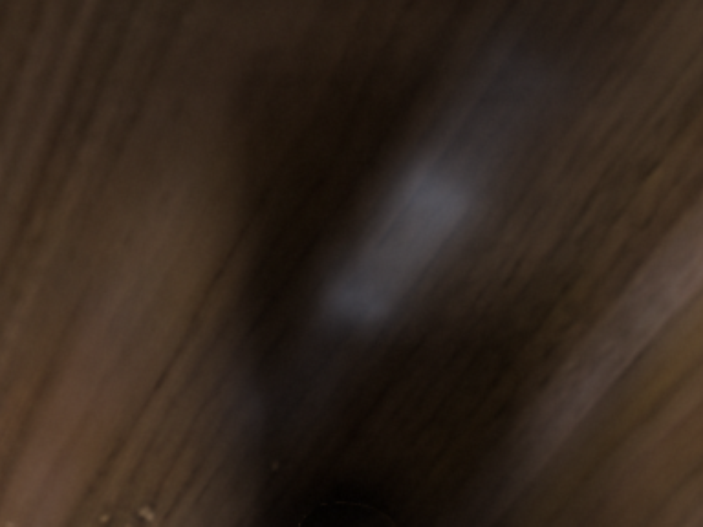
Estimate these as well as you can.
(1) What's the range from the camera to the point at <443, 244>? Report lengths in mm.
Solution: 109 millimetres
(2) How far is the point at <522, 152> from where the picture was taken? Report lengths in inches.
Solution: 4.1 inches
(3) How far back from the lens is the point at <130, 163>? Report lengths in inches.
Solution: 4.3 inches
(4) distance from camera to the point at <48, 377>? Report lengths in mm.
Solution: 122 millimetres
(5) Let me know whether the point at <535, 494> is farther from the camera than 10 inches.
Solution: no
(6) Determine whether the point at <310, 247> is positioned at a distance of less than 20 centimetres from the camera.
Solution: yes
